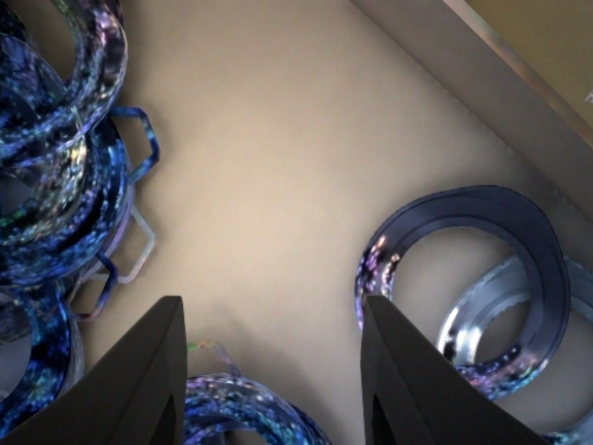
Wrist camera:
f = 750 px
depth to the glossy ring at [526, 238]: 25.2 cm
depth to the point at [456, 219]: 25.2 cm
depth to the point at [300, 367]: 25.9 cm
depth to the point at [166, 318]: 10.1 cm
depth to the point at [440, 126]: 26.2 cm
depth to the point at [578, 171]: 22.7 cm
